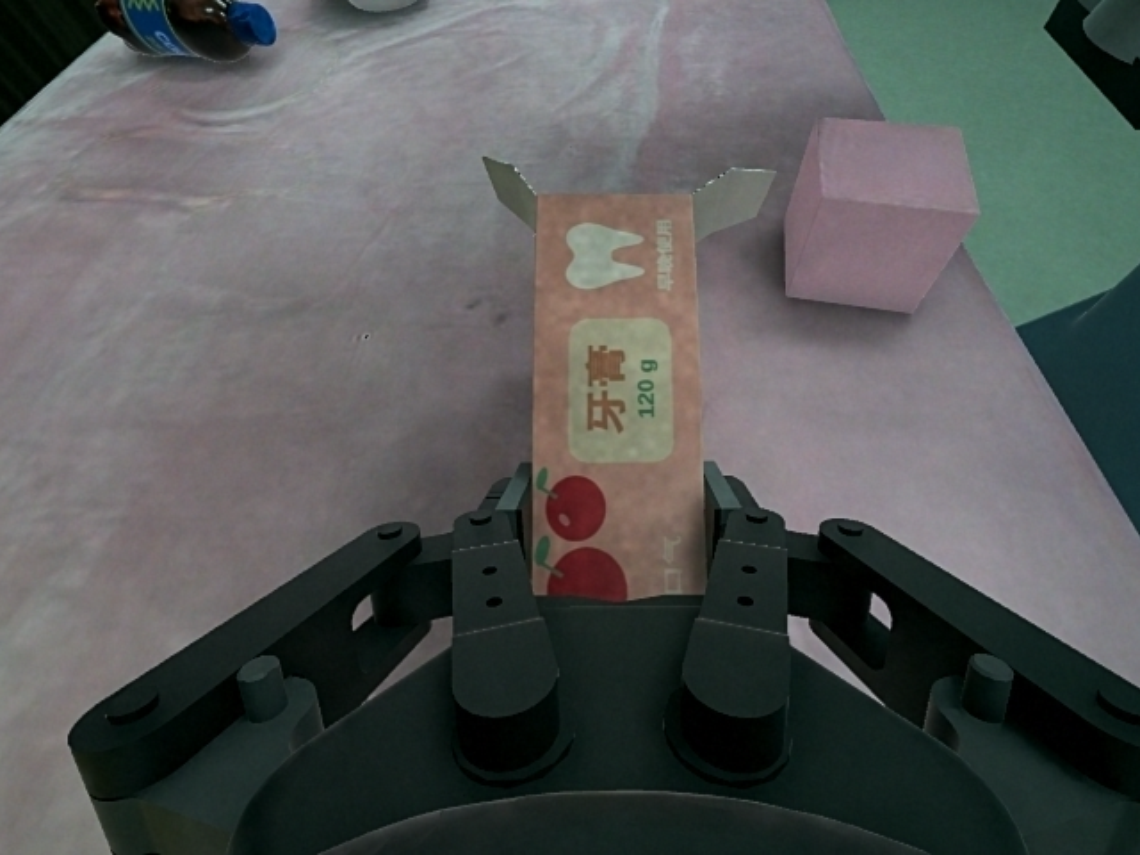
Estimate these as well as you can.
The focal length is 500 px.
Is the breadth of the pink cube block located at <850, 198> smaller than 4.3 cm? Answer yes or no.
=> no
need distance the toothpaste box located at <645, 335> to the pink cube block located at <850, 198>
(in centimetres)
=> 15.7
